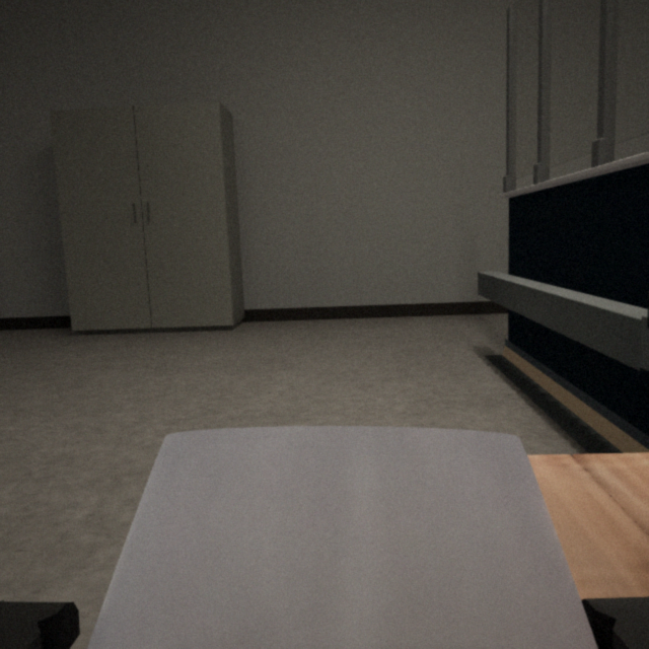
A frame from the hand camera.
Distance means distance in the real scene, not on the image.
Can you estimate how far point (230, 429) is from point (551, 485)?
17.6 in or so.
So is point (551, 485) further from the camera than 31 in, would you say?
nope
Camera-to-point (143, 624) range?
That's 2.4 in.
